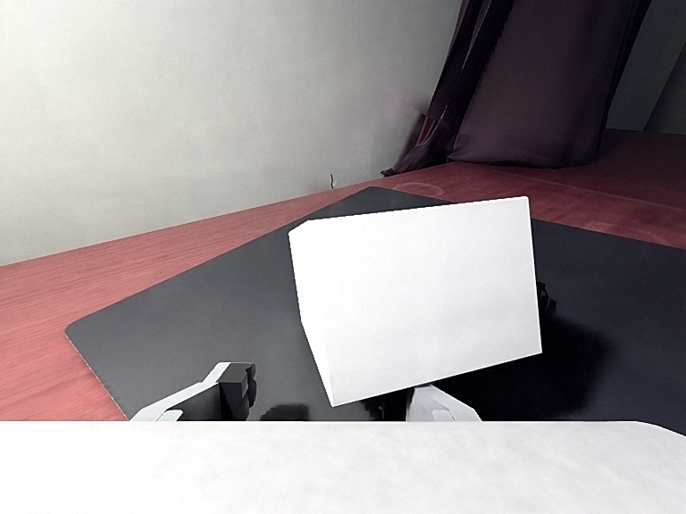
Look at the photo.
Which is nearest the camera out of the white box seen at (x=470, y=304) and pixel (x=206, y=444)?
pixel (x=206, y=444)
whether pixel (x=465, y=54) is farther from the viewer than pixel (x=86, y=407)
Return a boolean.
true
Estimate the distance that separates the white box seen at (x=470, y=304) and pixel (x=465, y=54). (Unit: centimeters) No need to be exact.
62 cm
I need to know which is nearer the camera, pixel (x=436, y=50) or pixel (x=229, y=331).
pixel (x=229, y=331)
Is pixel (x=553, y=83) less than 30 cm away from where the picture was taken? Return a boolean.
false
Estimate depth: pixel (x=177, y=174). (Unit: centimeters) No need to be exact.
35 cm
